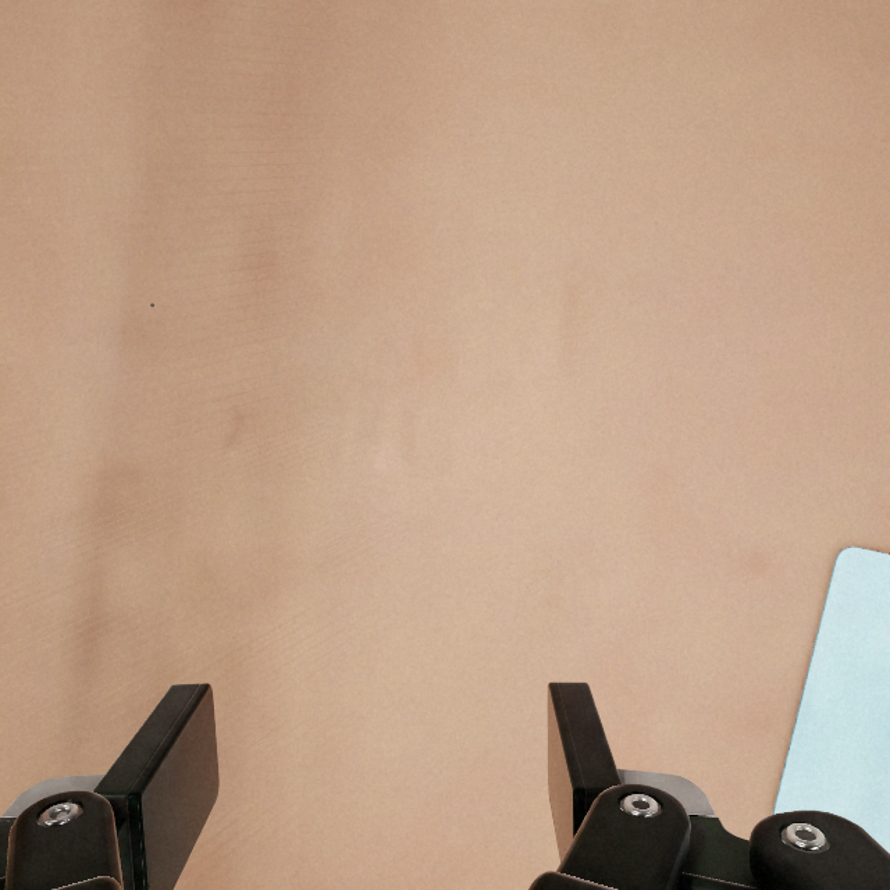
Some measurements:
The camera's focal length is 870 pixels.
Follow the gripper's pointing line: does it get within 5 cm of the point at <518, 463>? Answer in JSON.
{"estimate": false}
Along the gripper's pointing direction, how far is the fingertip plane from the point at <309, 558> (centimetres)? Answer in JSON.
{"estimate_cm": 42.6}
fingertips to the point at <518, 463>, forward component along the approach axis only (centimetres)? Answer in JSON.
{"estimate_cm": 44.2}
